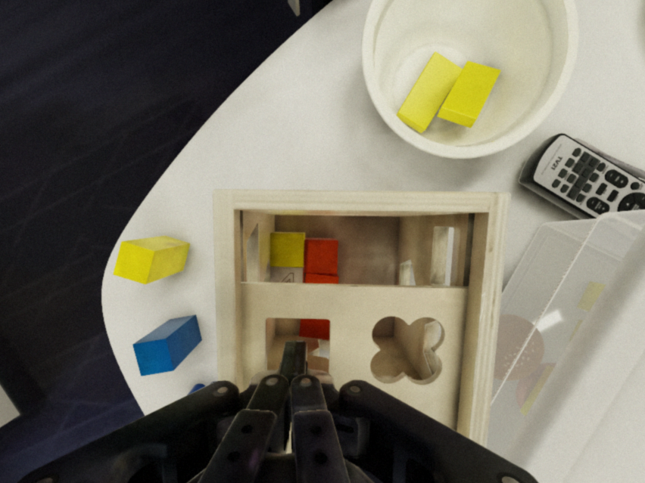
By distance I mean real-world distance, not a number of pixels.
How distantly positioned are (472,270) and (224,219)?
0.127 metres

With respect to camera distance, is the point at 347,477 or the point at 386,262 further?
the point at 386,262

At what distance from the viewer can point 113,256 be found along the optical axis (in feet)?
0.863

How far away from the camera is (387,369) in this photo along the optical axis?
0.206 m

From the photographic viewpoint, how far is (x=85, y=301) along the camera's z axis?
3.304 feet

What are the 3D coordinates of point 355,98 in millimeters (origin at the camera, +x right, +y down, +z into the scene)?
(30, -137, 260)

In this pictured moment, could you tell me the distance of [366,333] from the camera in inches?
5.60

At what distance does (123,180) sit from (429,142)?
1.158 m

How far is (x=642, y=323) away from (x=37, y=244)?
5.086ft

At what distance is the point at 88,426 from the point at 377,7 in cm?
165.0

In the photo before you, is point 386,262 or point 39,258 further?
point 39,258

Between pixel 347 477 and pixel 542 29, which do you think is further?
pixel 542 29

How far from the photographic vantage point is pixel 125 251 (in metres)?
0.203

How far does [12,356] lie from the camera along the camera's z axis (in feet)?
3.256

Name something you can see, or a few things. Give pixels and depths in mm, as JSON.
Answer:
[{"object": "yellow cube", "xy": [284, 246], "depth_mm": 225}, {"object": "red cube", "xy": [317, 248], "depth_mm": 226}, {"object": "yellow block", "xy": [437, 79], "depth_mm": 247}, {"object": "blue block", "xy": [154, 357], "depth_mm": 212}]

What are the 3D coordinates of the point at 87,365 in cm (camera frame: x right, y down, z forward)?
(-98.0, 51.8, 102.6)

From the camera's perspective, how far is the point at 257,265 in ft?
0.591

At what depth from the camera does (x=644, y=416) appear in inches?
6.62
